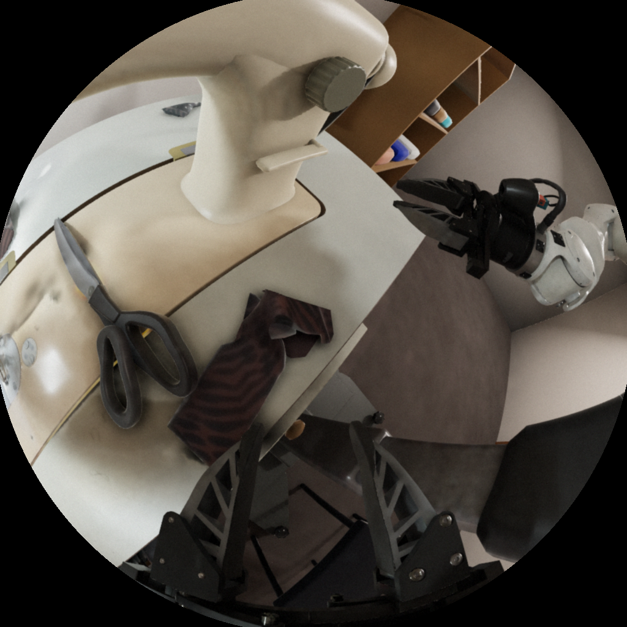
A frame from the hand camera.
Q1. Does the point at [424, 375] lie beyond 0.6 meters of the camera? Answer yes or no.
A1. yes

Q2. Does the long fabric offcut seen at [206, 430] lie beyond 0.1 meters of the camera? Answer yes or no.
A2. yes

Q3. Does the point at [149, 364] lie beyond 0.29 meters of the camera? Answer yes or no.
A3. no

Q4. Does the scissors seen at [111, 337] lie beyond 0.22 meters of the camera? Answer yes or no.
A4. no

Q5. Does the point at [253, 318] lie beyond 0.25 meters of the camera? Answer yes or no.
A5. no

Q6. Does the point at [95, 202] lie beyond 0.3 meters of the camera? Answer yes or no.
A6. no

